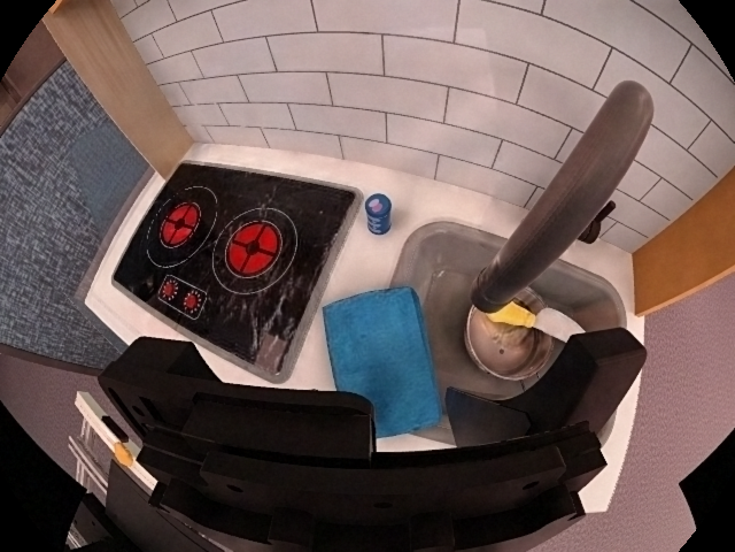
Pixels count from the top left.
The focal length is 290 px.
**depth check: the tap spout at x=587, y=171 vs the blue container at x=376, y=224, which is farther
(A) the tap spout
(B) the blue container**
(B)

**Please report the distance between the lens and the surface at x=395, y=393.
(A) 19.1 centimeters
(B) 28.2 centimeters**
(A)

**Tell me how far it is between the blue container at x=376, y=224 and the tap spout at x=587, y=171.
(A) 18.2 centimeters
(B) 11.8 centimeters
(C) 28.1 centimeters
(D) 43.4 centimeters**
(A)

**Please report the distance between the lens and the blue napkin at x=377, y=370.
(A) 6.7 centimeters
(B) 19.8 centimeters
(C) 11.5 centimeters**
(B)

